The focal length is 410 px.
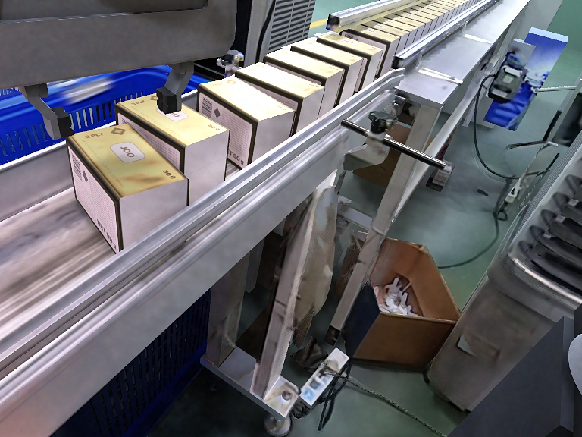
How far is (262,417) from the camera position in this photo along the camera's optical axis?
3.901 ft

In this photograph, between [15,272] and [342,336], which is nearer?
[15,272]

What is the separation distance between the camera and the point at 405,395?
4.441 ft

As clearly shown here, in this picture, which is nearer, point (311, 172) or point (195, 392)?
point (311, 172)

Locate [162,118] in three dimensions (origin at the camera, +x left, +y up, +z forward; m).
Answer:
(0.143, 0.111, 0.451)

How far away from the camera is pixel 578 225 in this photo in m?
0.912

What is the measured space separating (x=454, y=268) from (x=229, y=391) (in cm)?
118.8

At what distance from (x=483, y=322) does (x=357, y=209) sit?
0.444 m

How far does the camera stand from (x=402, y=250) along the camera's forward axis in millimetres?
1565

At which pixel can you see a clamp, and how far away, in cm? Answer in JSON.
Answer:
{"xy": [376, 130], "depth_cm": 63.4}

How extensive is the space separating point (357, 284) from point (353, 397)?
36.4cm

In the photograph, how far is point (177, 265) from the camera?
1.312 ft

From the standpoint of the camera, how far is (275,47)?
3.968ft

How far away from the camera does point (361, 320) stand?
134.9 cm

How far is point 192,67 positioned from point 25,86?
12.7 cm

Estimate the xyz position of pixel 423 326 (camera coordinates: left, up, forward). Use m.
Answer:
(-0.400, -0.328, 1.290)

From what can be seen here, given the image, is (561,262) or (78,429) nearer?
(78,429)

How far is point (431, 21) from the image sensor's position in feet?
3.769

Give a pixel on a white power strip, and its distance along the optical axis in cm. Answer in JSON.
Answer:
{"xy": [336, 359], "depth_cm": 134.9}
